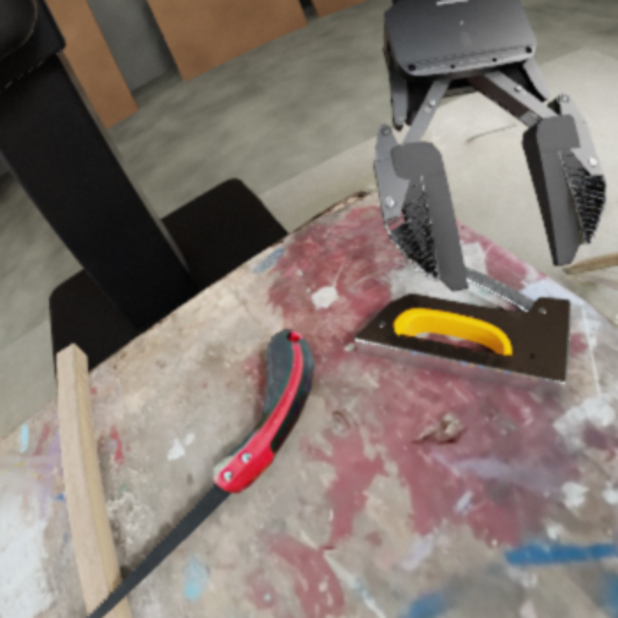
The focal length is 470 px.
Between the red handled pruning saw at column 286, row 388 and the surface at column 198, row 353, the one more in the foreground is the red handled pruning saw at column 286, row 388.
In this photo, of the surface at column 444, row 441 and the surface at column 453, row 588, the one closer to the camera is the surface at column 453, row 588.
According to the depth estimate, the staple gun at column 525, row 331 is 13.1 inches from the camera.
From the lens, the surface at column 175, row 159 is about 70.9 inches away.
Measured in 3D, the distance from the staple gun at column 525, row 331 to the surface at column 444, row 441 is 4.1 inches.
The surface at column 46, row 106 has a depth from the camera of 21.5 inches.
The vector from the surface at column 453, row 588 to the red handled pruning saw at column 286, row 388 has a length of 7.7 inches.
